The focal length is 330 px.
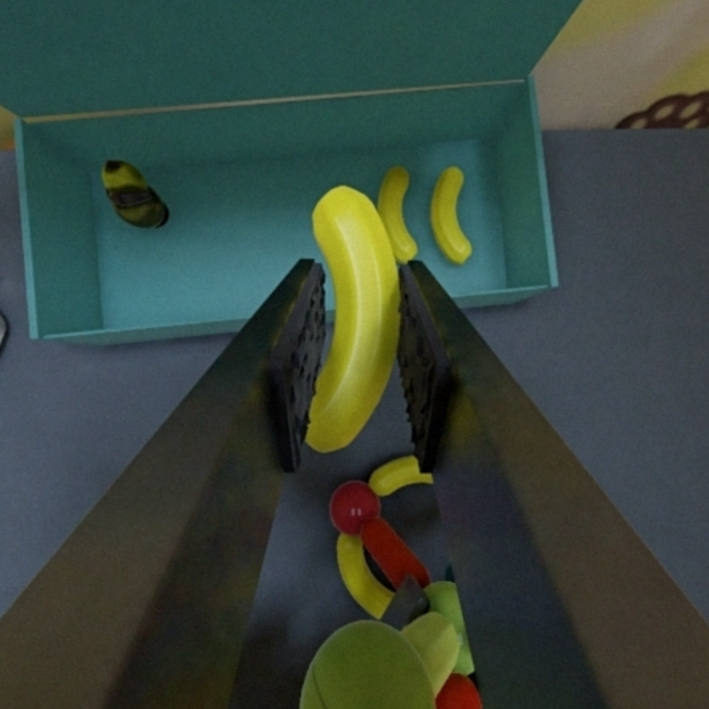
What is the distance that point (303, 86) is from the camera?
18.9 cm

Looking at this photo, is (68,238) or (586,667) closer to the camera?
(586,667)

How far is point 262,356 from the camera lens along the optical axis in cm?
4.4

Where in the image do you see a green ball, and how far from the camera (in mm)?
(360, 692), 73 mm

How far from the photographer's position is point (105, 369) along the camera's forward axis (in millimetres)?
248

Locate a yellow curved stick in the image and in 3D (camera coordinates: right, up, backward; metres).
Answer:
[363, 303], at (0.002, 0.012, -0.080)

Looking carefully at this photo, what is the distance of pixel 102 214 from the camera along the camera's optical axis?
25.0 centimetres

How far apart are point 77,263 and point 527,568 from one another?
297 mm

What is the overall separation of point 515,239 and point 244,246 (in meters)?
0.192

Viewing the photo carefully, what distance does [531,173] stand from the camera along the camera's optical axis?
19.9cm

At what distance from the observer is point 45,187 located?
213 mm

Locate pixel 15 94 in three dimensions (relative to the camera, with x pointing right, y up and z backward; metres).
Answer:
(-0.178, 0.137, -0.181)

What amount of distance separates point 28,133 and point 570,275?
366 mm

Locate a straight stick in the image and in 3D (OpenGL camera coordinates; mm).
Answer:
(393,552), at (22, -108, -178)

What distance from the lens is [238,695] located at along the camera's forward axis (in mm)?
237

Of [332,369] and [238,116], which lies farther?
[238,116]

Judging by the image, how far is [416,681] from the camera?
7.7 cm

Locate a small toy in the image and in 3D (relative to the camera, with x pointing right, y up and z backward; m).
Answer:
[122,195], at (-0.142, 0.097, -0.209)

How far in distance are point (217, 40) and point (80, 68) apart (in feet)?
0.234

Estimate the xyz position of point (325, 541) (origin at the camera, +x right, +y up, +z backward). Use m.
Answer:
(-0.020, -0.136, -0.239)

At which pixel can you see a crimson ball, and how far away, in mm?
[347, 511], 206 mm

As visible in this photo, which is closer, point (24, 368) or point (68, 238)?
point (68, 238)
